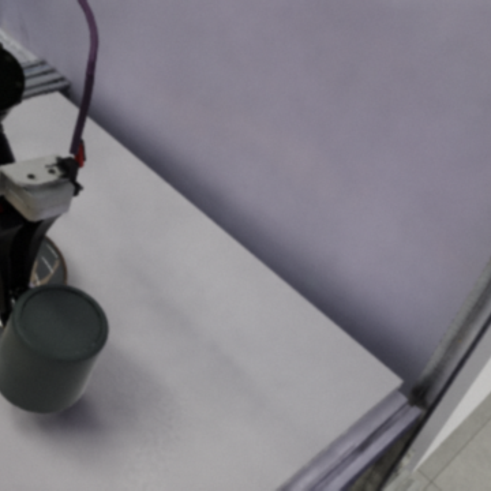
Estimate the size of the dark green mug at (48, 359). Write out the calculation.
Physical size ≈ 11.9 cm
Edges: (43, 412), (57, 283)
Size in the image = √((57 - 43)² + (412 - 283)²) = 130 px
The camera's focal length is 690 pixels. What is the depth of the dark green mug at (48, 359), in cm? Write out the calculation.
Distance from the camera = focal length × physical size / size in the image = 690 × 11.9 / 130 = 63.2 cm
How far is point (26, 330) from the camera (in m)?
0.588
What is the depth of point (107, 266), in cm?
83.4
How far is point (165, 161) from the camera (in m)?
1.023
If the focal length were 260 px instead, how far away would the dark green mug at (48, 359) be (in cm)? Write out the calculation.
Distance from the camera = focal length × physical size / size in the image = 260 × 11.9 / 130 = 23.8 cm
